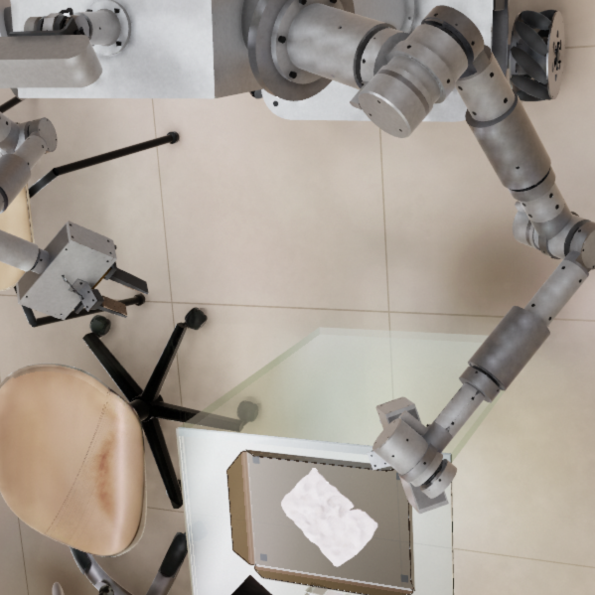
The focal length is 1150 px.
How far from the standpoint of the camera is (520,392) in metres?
2.704

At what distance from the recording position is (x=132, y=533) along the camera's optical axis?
2631 mm

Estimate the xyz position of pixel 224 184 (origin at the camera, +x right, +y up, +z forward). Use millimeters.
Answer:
(-181, 283, 2868)

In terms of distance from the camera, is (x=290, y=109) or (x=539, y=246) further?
(x=290, y=109)

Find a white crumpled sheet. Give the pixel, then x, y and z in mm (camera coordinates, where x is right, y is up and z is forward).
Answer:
(311, 510), at (25, -390, 2106)

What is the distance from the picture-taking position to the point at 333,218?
2778mm

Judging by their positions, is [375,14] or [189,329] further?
[189,329]

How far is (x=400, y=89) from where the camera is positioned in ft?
4.169

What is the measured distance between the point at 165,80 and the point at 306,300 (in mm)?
1473

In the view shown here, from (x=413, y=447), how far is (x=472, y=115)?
1.347 ft

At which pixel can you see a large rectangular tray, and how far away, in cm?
(262, 540), 217.5 cm

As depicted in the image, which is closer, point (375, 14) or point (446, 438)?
point (446, 438)

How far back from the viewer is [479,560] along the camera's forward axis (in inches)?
112.10

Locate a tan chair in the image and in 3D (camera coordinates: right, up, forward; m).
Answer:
(70, 485), at (-0.522, -0.432, 2.602)

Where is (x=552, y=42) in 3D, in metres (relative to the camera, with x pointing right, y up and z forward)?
(0.508, 0.509, 2.347)

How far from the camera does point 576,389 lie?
2.651 metres

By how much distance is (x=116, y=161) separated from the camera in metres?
2.972

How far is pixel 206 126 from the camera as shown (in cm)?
285.0

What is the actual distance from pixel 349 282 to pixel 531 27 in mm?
733

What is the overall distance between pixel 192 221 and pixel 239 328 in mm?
301
